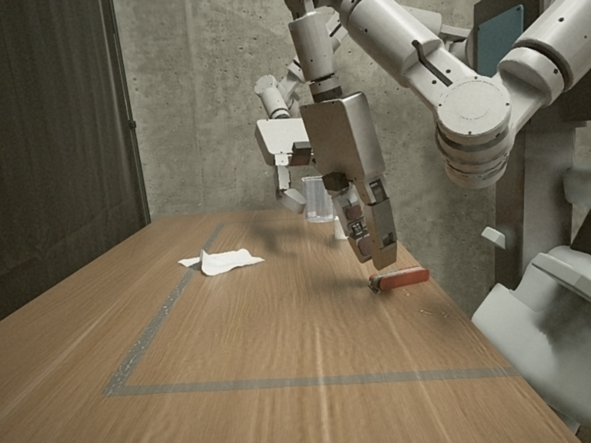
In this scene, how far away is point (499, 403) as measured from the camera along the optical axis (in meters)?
0.496

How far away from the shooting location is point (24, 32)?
971 millimetres

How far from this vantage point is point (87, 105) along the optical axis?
1.280m

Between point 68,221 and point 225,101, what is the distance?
80.0cm

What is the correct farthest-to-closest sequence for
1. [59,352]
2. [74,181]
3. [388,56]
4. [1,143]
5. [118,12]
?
[118,12] → [74,181] → [1,143] → [59,352] → [388,56]

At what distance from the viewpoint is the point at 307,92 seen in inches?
68.21

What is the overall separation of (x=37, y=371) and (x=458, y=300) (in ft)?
5.103

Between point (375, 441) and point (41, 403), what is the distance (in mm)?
366

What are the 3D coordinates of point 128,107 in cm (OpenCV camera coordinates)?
(-56.2, -38.5, 168.3)

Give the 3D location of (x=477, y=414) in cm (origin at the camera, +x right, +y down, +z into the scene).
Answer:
(17.5, 18.6, 48.0)

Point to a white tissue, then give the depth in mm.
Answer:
(208, 261), 1034 mm

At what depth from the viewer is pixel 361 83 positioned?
5.670 feet

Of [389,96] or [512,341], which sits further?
[389,96]

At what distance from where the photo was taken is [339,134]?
0.750 metres

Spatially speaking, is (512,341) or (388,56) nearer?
(388,56)

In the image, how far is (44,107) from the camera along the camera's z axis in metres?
1.024

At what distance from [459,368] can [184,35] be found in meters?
1.492

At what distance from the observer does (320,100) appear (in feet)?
2.489
